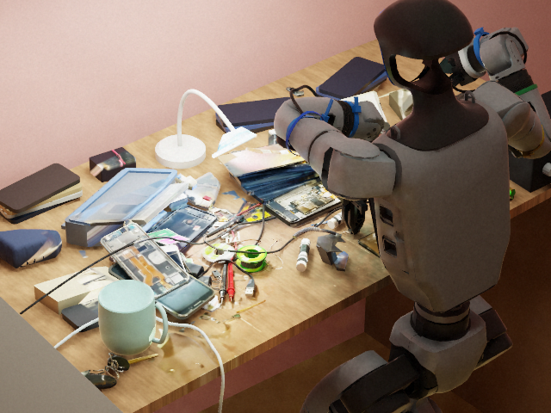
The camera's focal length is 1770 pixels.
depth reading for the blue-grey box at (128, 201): 2.94 m
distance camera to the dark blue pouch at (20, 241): 2.85 m
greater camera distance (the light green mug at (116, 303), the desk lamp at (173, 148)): The desk lamp
